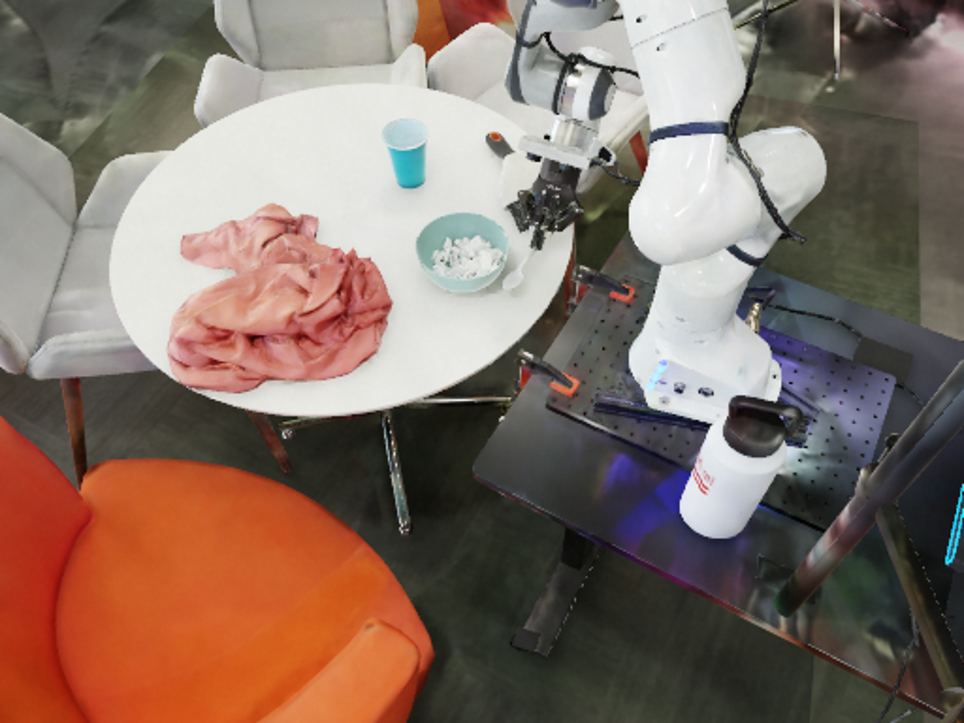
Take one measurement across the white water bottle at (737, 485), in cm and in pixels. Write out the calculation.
True size ~ 8.6 cm
Edge pixels: (695, 467), (762, 496)
Size in pixels = sqrt((762 - 695)**2 + (496 - 467)**2) = 73 px
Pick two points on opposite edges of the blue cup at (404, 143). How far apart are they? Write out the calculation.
True size ~ 13.5 cm
Edge pixels: (404, 119), (404, 187)
Size in pixels = 187 - 119 = 68 px
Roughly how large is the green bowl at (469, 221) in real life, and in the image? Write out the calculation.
True size ~ 17.0 cm
Edge pixels: (416, 252), (507, 252)
Size in pixels = 507 - 416 = 91 px
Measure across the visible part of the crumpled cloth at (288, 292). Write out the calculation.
True size ~ 36.6 cm
Edge pixels: (175, 310), (382, 278)
Size in pixels = sqrt((382 - 175)**2 + (310 - 278)**2) = 209 px
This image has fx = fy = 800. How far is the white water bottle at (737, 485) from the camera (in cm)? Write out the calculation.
Depth = focal length * true size / size in pixels = 800 * 8.6 / 73 = 94.2 cm
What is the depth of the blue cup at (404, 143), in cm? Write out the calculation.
Depth = focal length * true size / size in pixels = 800 * 13.5 / 68 = 158.8 cm
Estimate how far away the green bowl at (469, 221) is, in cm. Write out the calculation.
Depth = focal length * true size / size in pixels = 800 * 17.0 / 91 = 149.5 cm
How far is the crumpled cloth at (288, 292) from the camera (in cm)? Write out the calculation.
Depth = focal length * true size / size in pixels = 800 * 36.6 / 209 = 140.1 cm
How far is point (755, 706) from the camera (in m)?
1.74
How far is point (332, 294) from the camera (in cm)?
135.6
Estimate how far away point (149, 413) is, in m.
2.22
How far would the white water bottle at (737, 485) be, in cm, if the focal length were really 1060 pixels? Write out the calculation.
Depth = focal length * true size / size in pixels = 1060 * 8.6 / 73 = 124.9 cm
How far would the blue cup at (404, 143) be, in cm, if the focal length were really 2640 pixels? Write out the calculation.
Depth = focal length * true size / size in pixels = 2640 * 13.5 / 68 = 524.1 cm
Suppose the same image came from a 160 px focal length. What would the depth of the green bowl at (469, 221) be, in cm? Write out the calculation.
Depth = focal length * true size / size in pixels = 160 * 17.0 / 91 = 29.9 cm
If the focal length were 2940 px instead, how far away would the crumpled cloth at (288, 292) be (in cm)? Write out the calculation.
Depth = focal length * true size / size in pixels = 2940 * 36.6 / 209 = 514.9 cm
